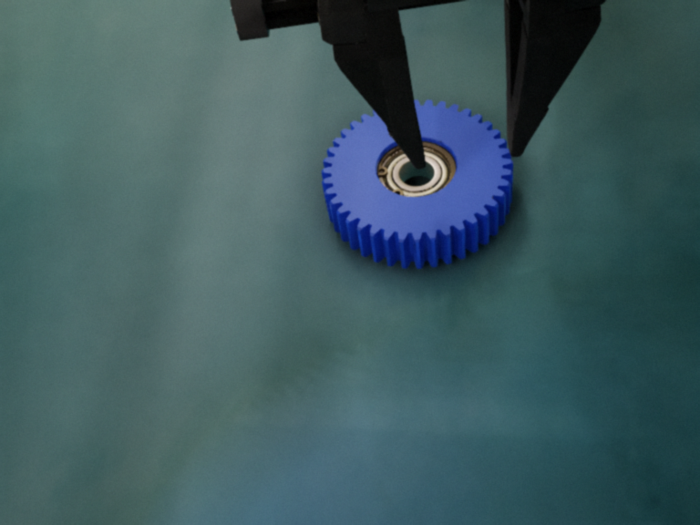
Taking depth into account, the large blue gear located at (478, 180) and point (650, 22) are fifteen centimetres apart.
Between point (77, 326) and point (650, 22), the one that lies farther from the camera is point (650, 22).
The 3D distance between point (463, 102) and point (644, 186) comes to ten centimetres.
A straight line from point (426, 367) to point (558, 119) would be fifteen centimetres long.
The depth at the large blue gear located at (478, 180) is forty-three centimetres.
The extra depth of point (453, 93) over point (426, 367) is nine centimetres.
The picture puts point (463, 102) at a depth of forty-nine centimetres.
